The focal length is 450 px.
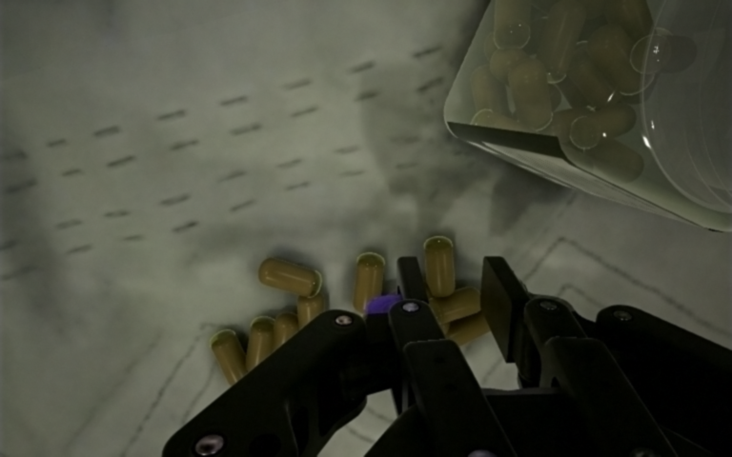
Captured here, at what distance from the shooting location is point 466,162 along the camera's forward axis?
18.8 centimetres

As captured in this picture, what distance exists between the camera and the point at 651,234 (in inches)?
7.73

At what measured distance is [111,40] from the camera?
15.9 cm

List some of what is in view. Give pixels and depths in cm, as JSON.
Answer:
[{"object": "capsule", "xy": [436, 250], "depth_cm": 19.1}]

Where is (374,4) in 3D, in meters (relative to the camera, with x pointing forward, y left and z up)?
(0.162, -0.003, 0.080)

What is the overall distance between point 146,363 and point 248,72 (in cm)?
14.3

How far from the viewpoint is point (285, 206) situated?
19.5 cm

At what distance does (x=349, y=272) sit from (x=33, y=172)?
134 millimetres

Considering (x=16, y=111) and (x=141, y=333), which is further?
(x=141, y=333)

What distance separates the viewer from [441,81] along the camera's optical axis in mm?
174

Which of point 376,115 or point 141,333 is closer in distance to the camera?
point 376,115

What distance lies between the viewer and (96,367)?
202 millimetres

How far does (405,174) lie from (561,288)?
3.52 inches

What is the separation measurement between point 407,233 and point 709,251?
130 millimetres

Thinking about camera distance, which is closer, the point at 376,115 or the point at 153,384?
the point at 376,115

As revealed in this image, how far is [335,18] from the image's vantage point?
0.16m

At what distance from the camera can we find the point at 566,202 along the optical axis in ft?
0.64

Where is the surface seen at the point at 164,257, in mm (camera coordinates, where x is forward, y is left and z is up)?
(189, 85, -12)
